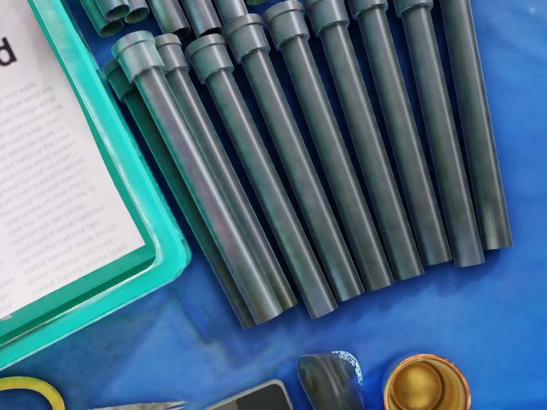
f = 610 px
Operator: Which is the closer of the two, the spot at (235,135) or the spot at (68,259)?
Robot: The spot at (68,259)
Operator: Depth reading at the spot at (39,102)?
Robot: About 0.395 m
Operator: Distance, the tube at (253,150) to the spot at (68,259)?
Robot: About 0.185 m
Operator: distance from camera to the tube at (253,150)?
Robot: About 0.500 m
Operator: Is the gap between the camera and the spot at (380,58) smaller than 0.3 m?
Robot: No
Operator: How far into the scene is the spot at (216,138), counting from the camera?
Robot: About 0.508 m
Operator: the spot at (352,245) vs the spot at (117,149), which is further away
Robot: The spot at (352,245)
